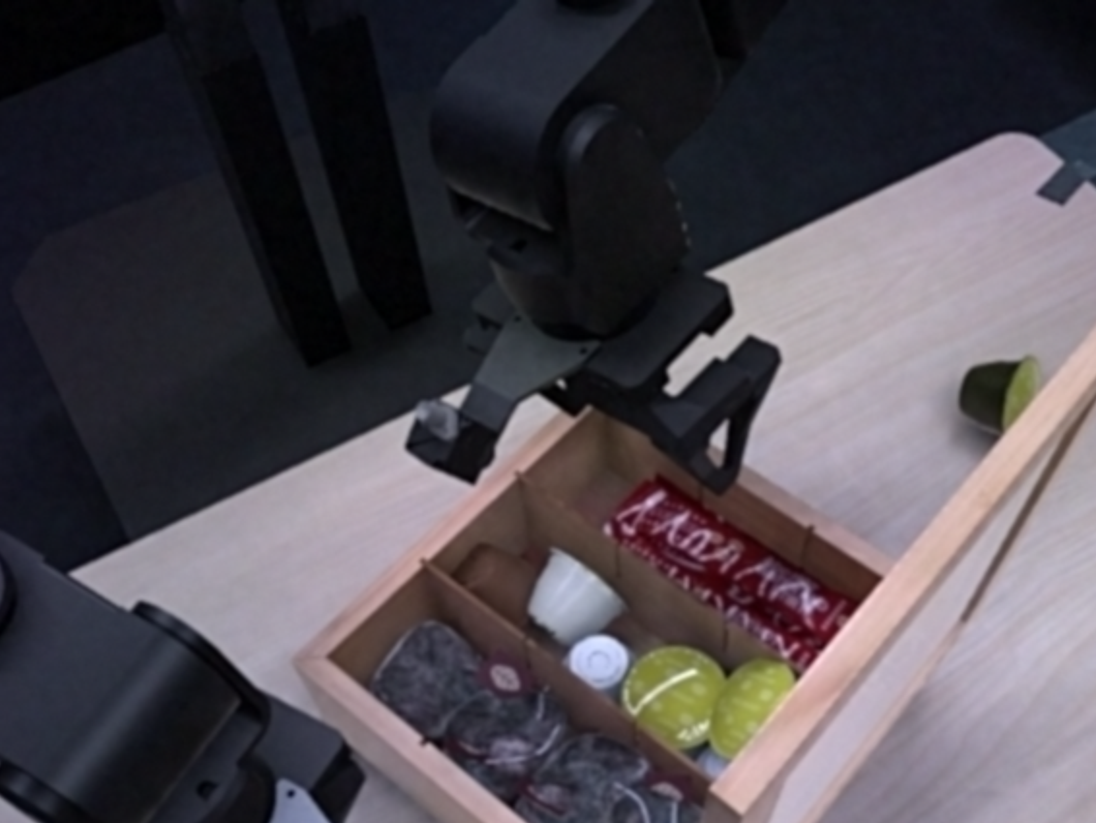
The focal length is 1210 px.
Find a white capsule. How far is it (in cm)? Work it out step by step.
Pixel: (574, 610)
Endpoints: (542, 573), (600, 631)
Span in the image = sqrt((600 - 542)^2 + (631 - 573)^2) = 82 px
Real span ≈ 4.3 cm
Distance from the camera = focal length * real span / span in the image = 1210 * 4.3 / 82 = 63.5 cm
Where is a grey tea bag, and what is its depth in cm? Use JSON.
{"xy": [618, 767], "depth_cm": 56.3}
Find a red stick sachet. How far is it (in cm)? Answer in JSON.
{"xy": [802, 587], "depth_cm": 62.7}
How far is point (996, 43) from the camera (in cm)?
193.0
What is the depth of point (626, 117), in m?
0.43
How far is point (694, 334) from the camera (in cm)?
49.3
